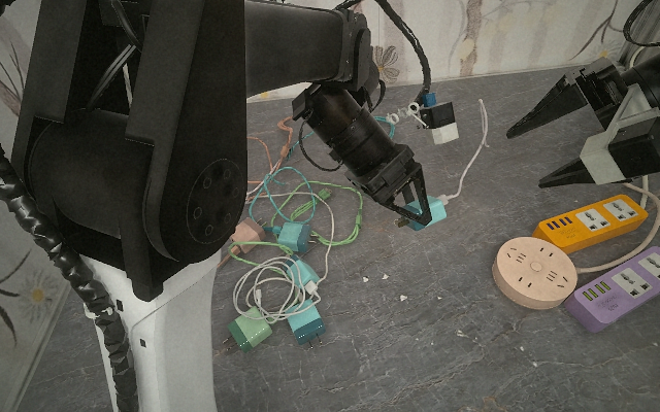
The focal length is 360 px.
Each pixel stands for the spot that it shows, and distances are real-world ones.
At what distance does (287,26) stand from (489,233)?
0.47 metres

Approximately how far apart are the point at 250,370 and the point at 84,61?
40.6 centimetres

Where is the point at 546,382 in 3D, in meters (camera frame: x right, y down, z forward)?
(0.258, 0.211, 0.430)

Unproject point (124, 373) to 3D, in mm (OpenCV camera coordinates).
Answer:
(-108, 88, 188)

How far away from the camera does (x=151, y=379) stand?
0.665 ft

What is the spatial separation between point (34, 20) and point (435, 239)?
2.554 feet

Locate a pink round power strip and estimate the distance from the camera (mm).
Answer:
(514,266), 498 mm

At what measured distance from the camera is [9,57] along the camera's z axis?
0.57 m

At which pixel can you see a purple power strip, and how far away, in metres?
[618,293], 0.460 metres

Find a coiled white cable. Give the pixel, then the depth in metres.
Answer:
(258, 294), 0.499 metres

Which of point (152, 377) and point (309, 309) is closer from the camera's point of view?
point (152, 377)

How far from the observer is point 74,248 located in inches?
7.14

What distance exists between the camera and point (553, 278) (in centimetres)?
48.1

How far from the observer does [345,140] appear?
1.313ft

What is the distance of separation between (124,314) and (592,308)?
514 millimetres

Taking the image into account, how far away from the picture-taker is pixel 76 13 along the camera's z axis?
15.9cm

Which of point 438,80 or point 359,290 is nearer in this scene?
point 359,290

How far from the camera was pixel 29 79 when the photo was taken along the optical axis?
0.547 feet

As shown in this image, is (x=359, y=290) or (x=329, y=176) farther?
(x=329, y=176)

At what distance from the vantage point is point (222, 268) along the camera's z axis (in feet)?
1.87

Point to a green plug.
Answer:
(248, 340)

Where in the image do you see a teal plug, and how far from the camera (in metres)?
(437,211), 0.449 metres

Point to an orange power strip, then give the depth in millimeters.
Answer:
(561, 227), 530 millimeters
